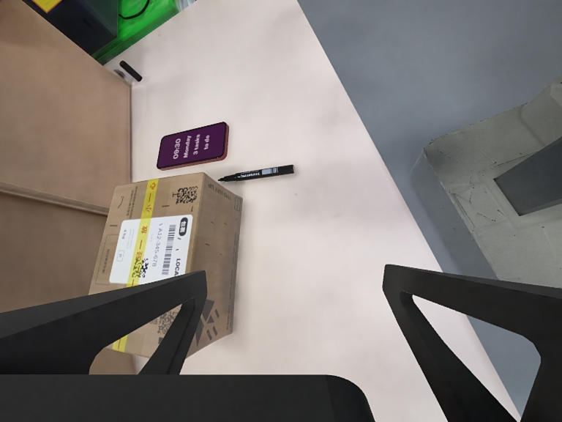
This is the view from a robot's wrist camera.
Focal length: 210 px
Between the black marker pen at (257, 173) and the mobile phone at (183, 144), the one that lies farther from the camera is the mobile phone.
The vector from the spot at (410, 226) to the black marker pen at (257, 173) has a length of twenty-two centimetres.
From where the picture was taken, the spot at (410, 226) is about twenty-six centimetres away.
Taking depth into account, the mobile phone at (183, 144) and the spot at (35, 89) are twenty-two centimetres apart.
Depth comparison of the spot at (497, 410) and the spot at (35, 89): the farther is the spot at (35, 89).
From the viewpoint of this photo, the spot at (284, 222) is thirty-one centimetres away.
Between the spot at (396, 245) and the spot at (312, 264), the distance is eleven centimetres.
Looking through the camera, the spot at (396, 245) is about twenty-five centimetres away.
